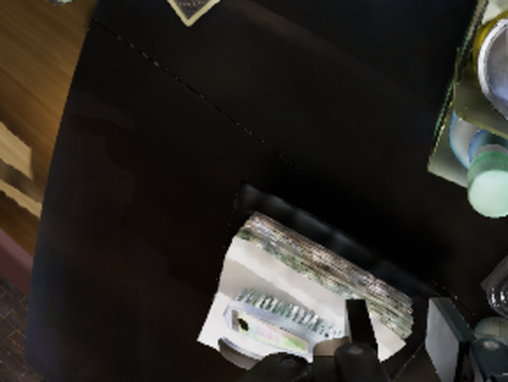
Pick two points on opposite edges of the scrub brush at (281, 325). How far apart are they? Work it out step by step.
Actual size ≈ 4.3 cm
Endpoints: (272, 348), (290, 304)
Size in the image = √((290 − 272)² + (348 − 304)²) = 48 px
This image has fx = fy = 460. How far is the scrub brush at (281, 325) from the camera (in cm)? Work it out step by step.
Depth = focal length × actual size / size in the image = 460 × 4.3 / 48 = 41.2 cm
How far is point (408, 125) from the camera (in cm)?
35.4
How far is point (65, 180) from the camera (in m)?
0.524
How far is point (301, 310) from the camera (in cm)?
39.7
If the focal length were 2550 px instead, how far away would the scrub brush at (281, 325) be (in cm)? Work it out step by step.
Depth = focal length × actual size / size in the image = 2550 × 4.3 / 48 = 228.4 cm
